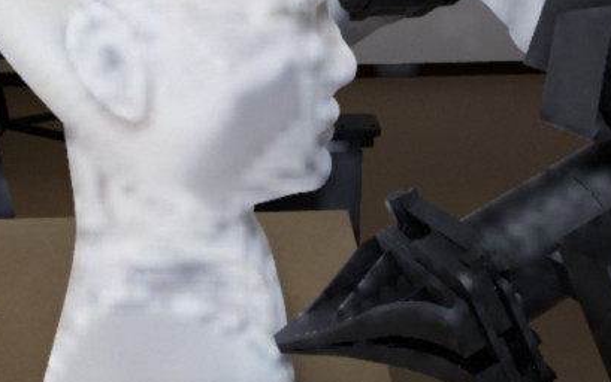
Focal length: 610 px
[request] Is the surface at <551, 196> at a shallower depth than the surface at <180, 239>?
[reply] yes
[request] The surface at <534, 36> or the surface at <241, 235>: which one is farther away from the camera? Answer in a sentence.
[reply] Of the two, the surface at <534, 36> and the surface at <241, 235>, the farther is the surface at <241, 235>.
[request] I'm trying to tell which is farther from the camera, the surface at <200, 173> or the surface at <18, 18>. Answer in a sentence.
[reply] Looking at the surface at <200, 173> and the surface at <18, 18>, the one further back is the surface at <200, 173>.
[request] Could you tell me how far apart the surface at <180, 239> and the surface at <566, 202> really are? Answer in a sentence.
[reply] Measured point to point, the surface at <180, 239> and the surface at <566, 202> are 0.201 m apart.
[request] From the camera, how far is the surface at <566, 202>? Answer in a sentence.
[reply] Looking through the camera, the surface at <566, 202> is about 0.271 m away.
